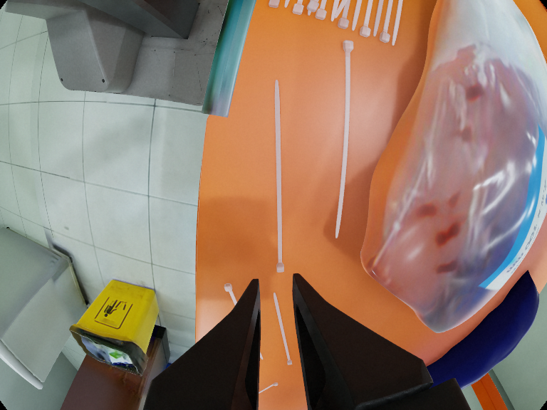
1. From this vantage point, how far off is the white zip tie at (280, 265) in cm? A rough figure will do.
About 12 centimetres.
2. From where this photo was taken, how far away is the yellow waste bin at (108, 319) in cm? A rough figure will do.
About 88 centimetres.
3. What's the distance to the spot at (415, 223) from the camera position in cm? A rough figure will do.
About 8 centimetres.
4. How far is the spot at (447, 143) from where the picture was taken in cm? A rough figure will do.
About 7 centimetres.
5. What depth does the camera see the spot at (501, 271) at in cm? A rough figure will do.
About 8 centimetres.
